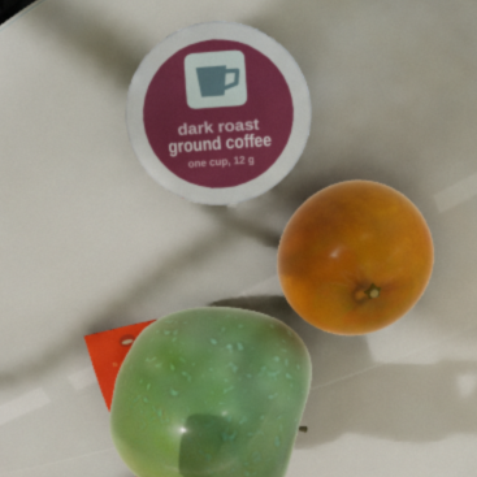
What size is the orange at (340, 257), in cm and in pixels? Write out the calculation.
Actual span ≈ 5.0 cm
Edges: (277, 257), (433, 257)
Apparent span = 433 − 277 = 156 px
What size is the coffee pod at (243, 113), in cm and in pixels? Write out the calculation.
Actual span ≈ 5.0 cm
Edges: (124, 113), (310, 113)
Apparent span = 310 − 124 = 186 px
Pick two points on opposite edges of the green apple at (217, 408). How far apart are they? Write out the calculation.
Actual span ≈ 5.9 cm
Edges: (114, 389), (300, 423)
Apparent span = √((300 − 114)² + (423 − 389)²) = 189 px
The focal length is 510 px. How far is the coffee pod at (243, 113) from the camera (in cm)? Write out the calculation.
Depth = focal length × actual span ÷ apparent span = 510 × 5.0 ÷ 186 = 13.7 cm
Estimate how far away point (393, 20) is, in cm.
16.8
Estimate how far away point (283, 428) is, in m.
0.15
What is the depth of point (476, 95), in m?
0.18
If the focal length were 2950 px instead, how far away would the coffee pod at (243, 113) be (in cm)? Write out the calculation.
Depth = focal length × actual span ÷ apparent span = 2950 × 5.0 ÷ 186 = 79.3 cm
